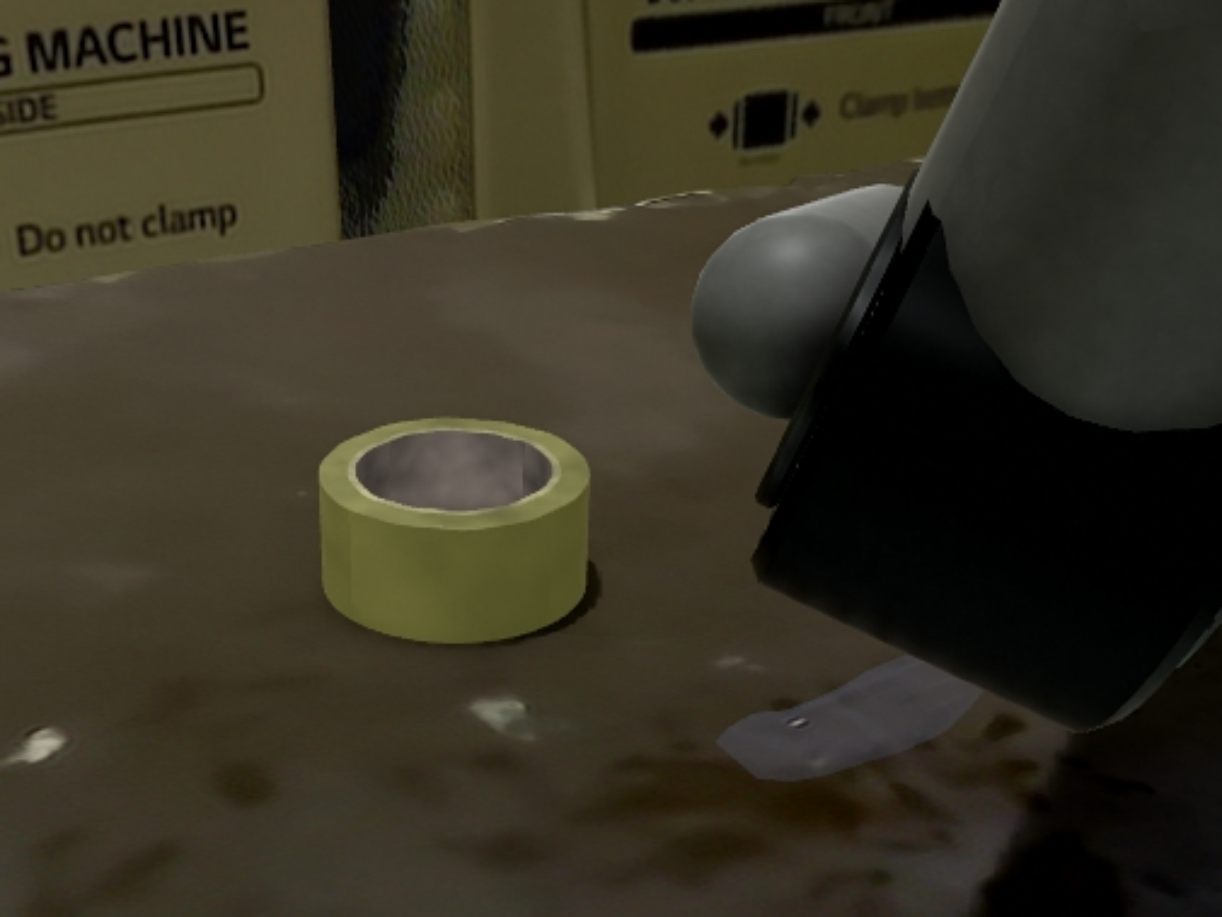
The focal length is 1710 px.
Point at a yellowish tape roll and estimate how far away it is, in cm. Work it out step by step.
Position in the image: (468, 521)
Edges: (321, 531), (587, 531)
Apparent size = 587 − 321 = 266 px
Physical size ≈ 9.8 cm
Distance from the camera = focal length × physical size / apparent size = 1710 × 9.8 / 266 = 63.0 cm
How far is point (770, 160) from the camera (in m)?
1.625
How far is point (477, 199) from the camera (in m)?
1.508
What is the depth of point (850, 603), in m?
0.275
